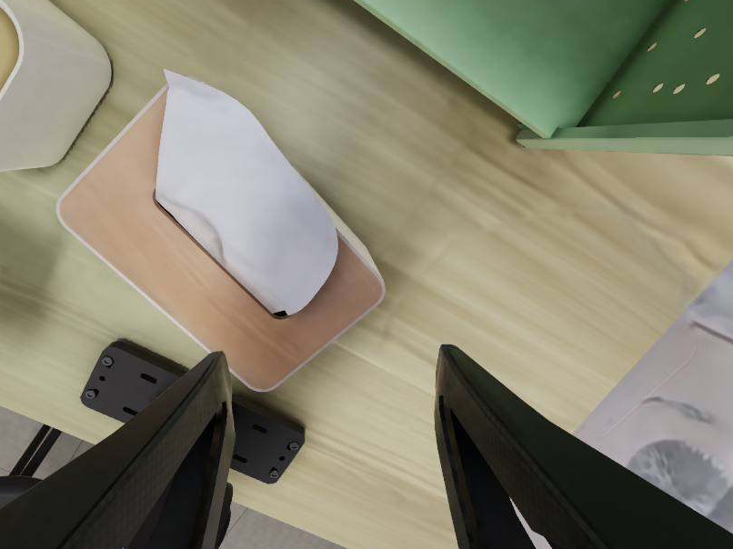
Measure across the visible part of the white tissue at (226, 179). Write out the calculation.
Real span ≈ 12.2 cm
Edge pixels: (163, 119), (328, 277)
Span in the image = √((328 − 163)² + (277 − 119)²) = 228 px
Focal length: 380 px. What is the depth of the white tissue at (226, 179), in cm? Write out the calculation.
Depth = focal length × real span ÷ span in the image = 380 × 12.2 ÷ 228 = 20.3 cm
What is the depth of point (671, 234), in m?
0.340
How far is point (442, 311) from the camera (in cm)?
35.3
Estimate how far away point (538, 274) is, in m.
0.346
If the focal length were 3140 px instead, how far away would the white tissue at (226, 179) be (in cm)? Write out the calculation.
Depth = focal length × real span ÷ span in the image = 3140 × 12.2 ÷ 228 = 168.0 cm
